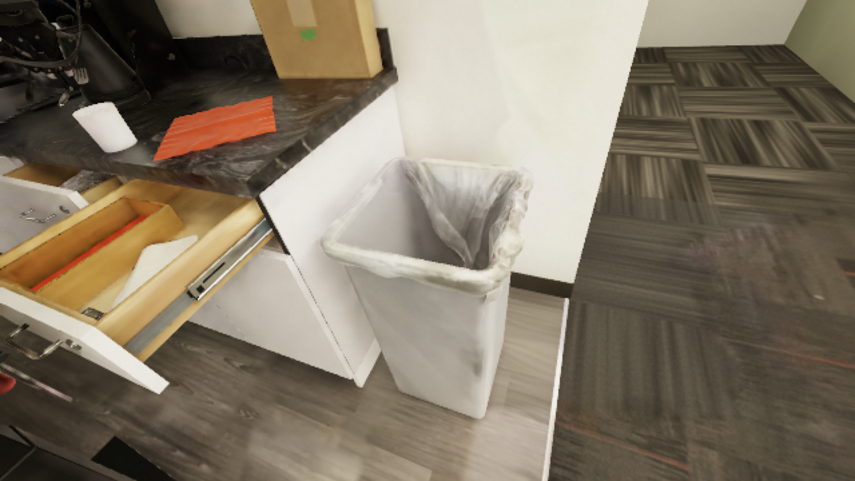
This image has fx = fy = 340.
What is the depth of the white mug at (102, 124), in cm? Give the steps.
Actual span ≈ 11.0 cm
Edges: (90, 105), (119, 150)
Span in the image = √((119 − 90)² + (150 − 105)²) = 54 px
Distance = focal length × actual span / span in the image = 340 × 11.0 / 54 = 69.3 cm
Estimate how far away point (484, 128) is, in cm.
102.3
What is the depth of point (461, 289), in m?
0.594
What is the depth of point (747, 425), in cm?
97.5
